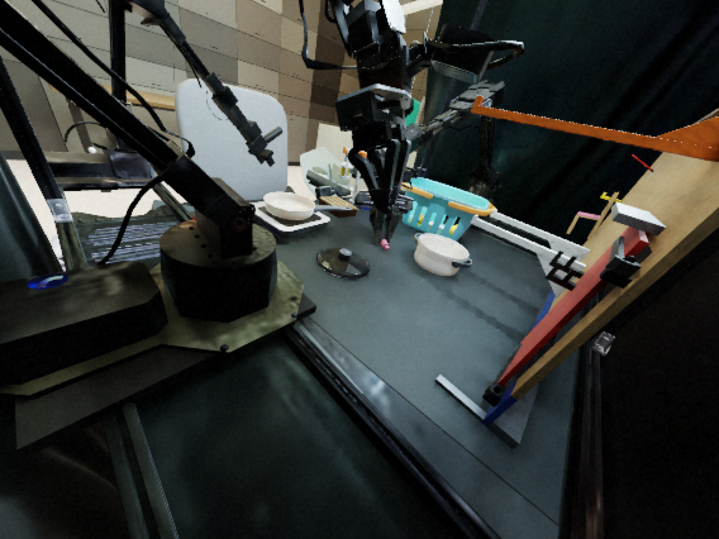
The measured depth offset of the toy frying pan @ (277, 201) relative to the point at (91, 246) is 0.228m.
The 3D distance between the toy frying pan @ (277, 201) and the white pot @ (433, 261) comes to 0.398m.
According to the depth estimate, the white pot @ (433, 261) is 0.553m from the camera.
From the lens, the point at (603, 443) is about 0.301m away.
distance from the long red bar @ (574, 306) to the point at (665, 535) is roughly 0.165m
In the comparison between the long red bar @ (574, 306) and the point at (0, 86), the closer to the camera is the long red bar @ (574, 306).
